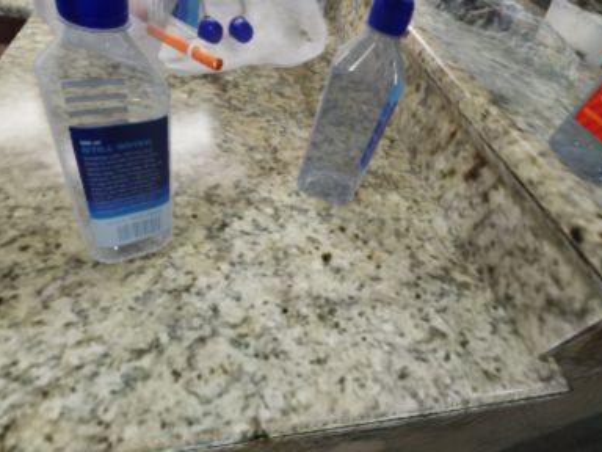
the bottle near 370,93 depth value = 28.3 cm.
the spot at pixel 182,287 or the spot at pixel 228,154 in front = The spot at pixel 182,287.
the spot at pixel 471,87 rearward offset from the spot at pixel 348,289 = 6.3 cm.
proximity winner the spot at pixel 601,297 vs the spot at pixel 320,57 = The spot at pixel 601,297.
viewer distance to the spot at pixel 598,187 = 28.3 cm.
